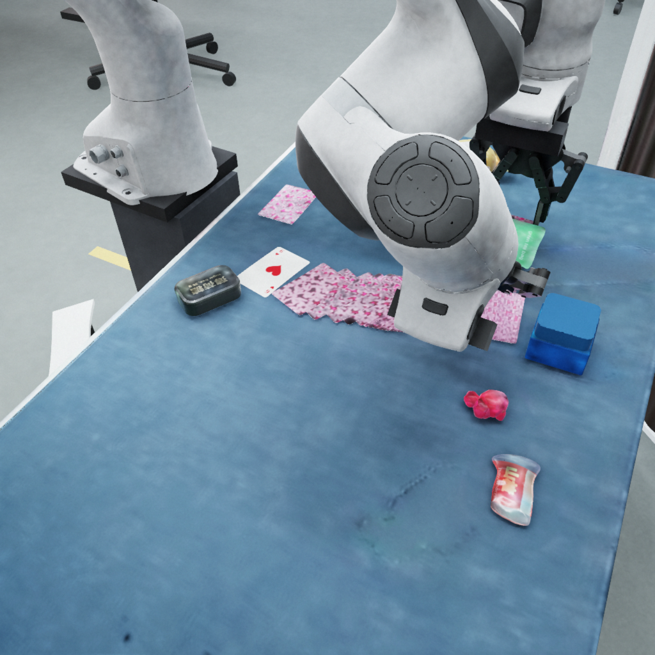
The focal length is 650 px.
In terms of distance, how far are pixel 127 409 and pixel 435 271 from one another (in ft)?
1.308

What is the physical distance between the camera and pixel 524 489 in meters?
0.600

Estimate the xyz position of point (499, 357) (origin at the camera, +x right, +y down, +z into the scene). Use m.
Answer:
(0.192, 0.034, 0.728)

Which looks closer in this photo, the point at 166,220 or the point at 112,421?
the point at 112,421

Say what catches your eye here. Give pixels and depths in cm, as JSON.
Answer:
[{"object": "black tin", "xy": [214, 285], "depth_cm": 78.6}, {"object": "pink card", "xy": [286, 208], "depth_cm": 93.9}, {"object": "blue block", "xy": [554, 341], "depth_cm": 69.2}, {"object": "red wrapped snack", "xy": [515, 504], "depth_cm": 59.0}]

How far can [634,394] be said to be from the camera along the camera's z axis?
2.253ft

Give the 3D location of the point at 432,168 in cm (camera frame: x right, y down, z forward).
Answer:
(6.4, -9.6, 39.5)

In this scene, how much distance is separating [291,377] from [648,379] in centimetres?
38.4

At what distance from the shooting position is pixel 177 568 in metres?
0.563

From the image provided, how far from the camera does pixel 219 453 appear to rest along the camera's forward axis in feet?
2.121

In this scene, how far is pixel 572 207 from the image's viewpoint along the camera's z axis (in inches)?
36.49

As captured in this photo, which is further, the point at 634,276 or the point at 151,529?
the point at 634,276

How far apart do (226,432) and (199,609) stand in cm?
17.8

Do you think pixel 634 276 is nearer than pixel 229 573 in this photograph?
No

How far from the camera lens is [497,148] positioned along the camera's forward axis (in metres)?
0.784

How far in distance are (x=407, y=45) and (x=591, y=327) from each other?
381 millimetres

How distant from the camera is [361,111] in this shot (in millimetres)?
443

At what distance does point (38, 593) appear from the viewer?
0.551 metres
